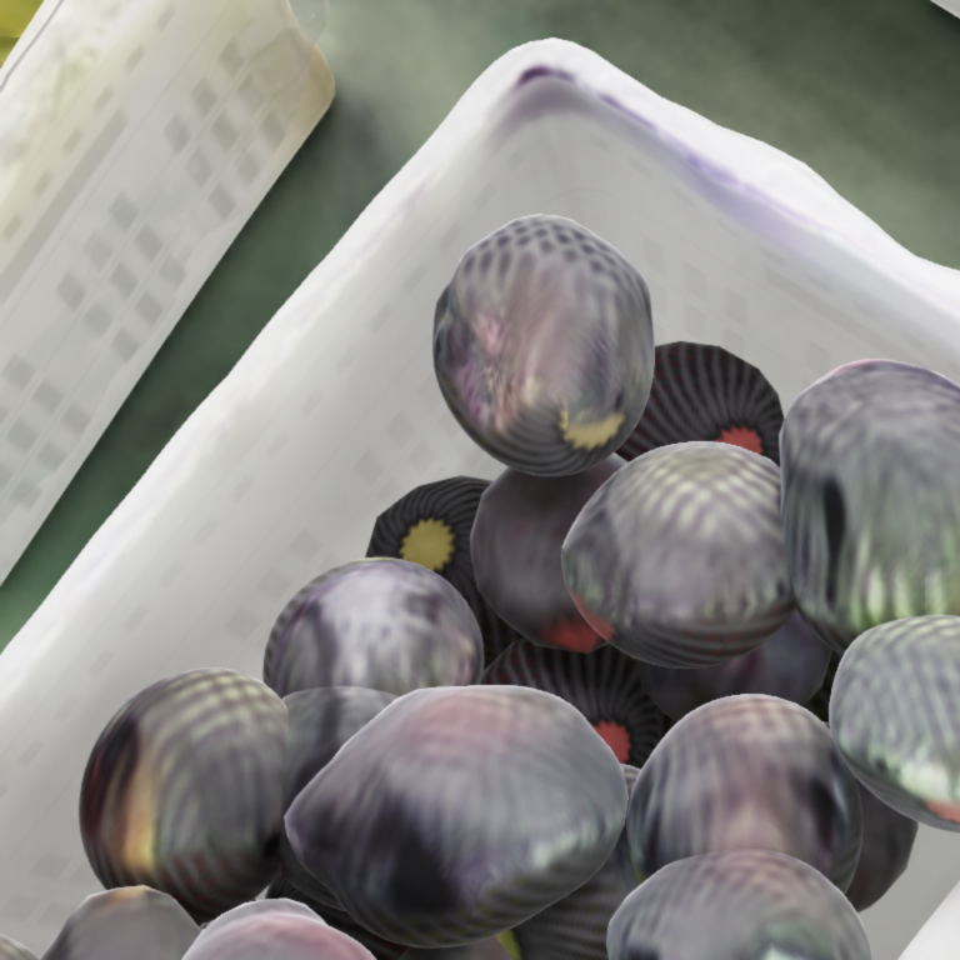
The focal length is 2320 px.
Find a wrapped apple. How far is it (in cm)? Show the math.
Pixel: (905, 433)
Opposite edges: (873, 358), (913, 616)
Size in the image = √((913 − 873)² + (616 − 358)²) = 261 px
Real size ≈ 10.1 cm
Distance = focal length × real size / size in the image = 2320 × 10.1 / 261 = 89.8 cm
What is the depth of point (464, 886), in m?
0.820
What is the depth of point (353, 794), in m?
0.840
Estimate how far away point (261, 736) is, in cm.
87.8
